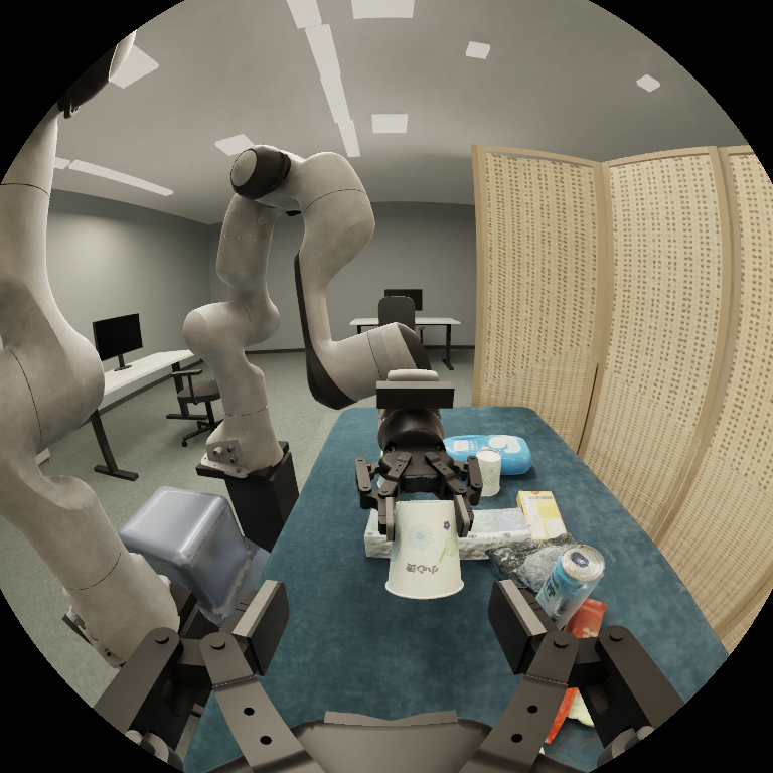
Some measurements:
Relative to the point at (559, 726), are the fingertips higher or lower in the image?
The fingertips are higher in the image.
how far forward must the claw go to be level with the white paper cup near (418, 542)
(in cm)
Roughly 11.7 centimeters ahead of the tips.
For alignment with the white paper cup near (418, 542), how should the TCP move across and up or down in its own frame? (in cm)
Move 2.5 centimeters right and 3.6 centimeters down.
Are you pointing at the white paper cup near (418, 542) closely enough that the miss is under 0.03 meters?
no
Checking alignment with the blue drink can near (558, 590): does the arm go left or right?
From what I can see, right.
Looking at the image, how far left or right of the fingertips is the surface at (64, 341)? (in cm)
It's 30.9 centimeters left.
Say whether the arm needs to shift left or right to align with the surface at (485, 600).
Right, that's it.
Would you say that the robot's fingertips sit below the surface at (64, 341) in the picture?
Yes.
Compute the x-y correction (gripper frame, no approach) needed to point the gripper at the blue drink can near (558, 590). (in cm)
The gripper should go 18.4 centimeters right and 12.9 centimeters down.
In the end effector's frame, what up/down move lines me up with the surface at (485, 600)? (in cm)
The up/down move of the end effector in its own frame that lines it up with the surface at (485, 600) is 21.3 centimeters down.
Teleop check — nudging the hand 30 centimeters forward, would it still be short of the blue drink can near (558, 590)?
no
